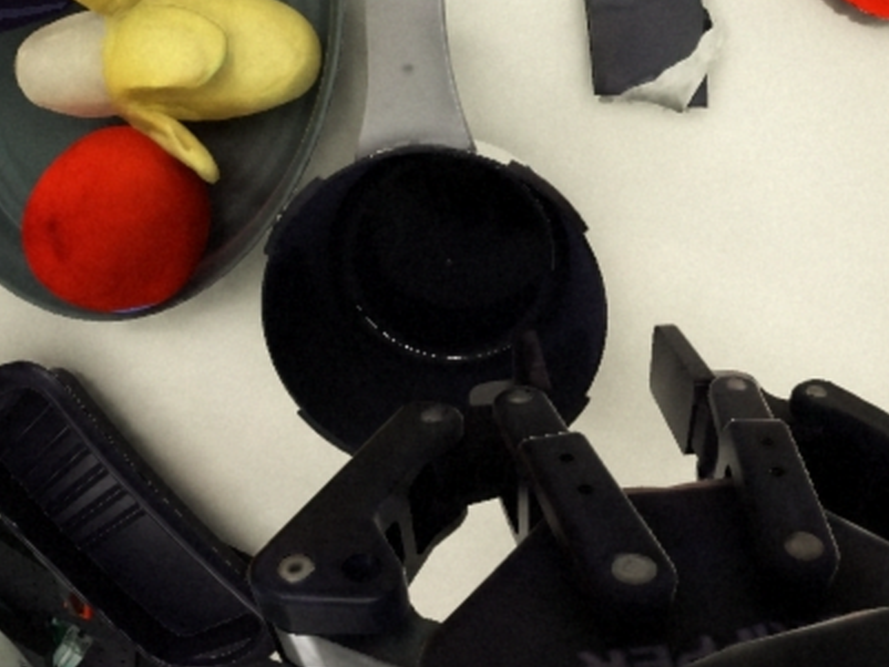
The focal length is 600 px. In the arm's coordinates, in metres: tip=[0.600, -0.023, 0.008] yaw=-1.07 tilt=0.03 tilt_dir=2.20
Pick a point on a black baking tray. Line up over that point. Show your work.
Black baking tray: pixel (107, 550)
Going straight down, the gripper lands at: (562, 263)
Offset right in the image ≈ -0.304 m
Offset up in the image ≈ -0.193 m
Image right, in the arm's axes = (cos(yaw), sin(yaw)) = (cos(-1.07), sin(-1.07)) = (0.480, -0.877)
Image up, in the arm's axes = (-sin(yaw), cos(yaw)) = (0.877, 0.480)
Move = offset right · image right + offset up · image up = -0.304 · (0.480, -0.877) + (-0.193) · (0.877, 0.480) = (-0.315, 0.174) m
Target = tip + move = (0.600, -0.023) + (-0.315, 0.174) = (0.285, 0.151) m
Length of the move = √((-0.315)² + 0.174²) = 0.360 m
Lined up before moving (within 0.02 m)? 0.360 ≥ 0.02, so no
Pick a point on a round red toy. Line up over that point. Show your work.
Round red toy: pixel (118, 255)
Going straight down, the gripper lands at: (562, 263)
Offset right in the image ≈ -0.164 m
Offset up in the image ≈ 0.030 m
Image right, in the arm's axes = (cos(yaw), sin(yaw)) = (cos(-1.07), sin(-1.07)) = (0.480, -0.877)
Image up, in the arm's axes = (-sin(yaw), cos(yaw)) = (0.877, 0.480)
Move = offset right · image right + offset up · image up = -0.164 · (0.480, -0.877) + 0.030 · (0.877, 0.480) = (-0.052, 0.158) m
Target = tip + move = (0.600, -0.023) + (-0.052, 0.158) = (0.548, 0.135) m
Length of the move = √((-0.052)² + 0.158²) = 0.166 m
Lined up before moving (within 0.02 m)? 0.166 ≥ 0.02, so no
